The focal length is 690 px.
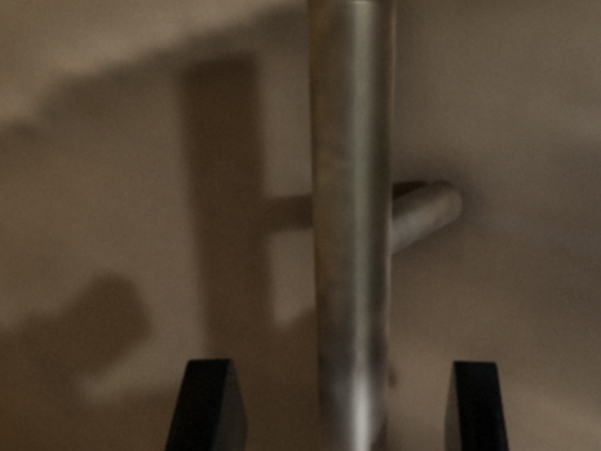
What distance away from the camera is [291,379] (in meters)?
0.177

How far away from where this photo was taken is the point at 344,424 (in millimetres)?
113

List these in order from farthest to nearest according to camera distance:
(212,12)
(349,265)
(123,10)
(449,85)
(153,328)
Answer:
(153,328) > (123,10) > (212,12) > (449,85) > (349,265)

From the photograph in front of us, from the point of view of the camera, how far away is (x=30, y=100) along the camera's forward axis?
22.3 centimetres

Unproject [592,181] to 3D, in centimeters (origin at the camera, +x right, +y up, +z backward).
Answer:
(4.7, 0.7, -10.9)

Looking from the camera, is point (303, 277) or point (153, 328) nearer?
point (303, 277)

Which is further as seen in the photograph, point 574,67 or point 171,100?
point 171,100

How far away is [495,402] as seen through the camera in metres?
0.101

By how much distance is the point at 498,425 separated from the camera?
0.322 feet

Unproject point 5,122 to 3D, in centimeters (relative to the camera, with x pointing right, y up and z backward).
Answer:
(-9.5, 3.3, -23.8)

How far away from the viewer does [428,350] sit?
14.3 cm

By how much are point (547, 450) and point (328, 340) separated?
5.5cm

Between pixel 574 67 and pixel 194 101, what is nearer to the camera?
pixel 574 67

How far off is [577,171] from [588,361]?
35 mm

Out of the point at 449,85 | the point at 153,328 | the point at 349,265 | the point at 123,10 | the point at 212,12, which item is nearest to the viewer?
the point at 349,265

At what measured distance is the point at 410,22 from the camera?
0.124 meters

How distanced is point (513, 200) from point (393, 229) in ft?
0.085

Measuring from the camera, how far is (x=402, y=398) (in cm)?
15.2

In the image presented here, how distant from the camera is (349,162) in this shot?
96 mm

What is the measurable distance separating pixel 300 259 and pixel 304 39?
4.9 centimetres

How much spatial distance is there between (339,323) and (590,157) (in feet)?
0.159

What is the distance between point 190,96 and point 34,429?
0.199m

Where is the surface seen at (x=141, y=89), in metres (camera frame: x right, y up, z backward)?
(-0.040, 0.034, -0.184)
